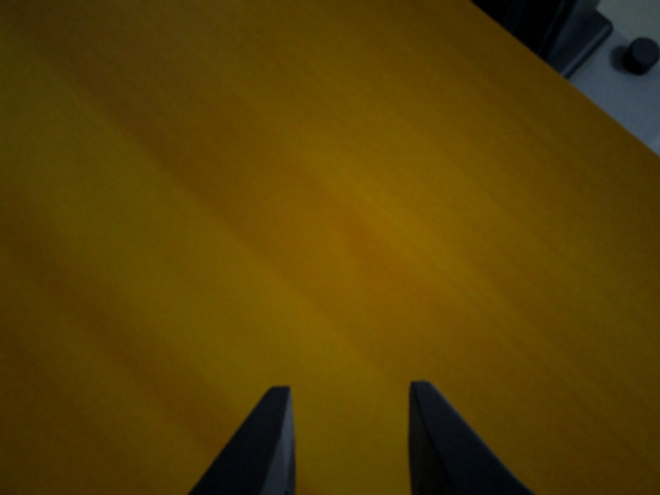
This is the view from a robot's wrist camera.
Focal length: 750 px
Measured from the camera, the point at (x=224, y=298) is 311 mm away.
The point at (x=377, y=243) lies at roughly 314 mm from the camera.
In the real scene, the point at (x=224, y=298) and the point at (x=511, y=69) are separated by 161 mm, point to point.
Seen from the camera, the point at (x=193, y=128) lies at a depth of 328 mm.
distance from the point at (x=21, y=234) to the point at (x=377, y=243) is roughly 149 mm
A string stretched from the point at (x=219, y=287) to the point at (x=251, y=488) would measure 239 mm.
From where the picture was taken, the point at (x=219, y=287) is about 312 mm away.
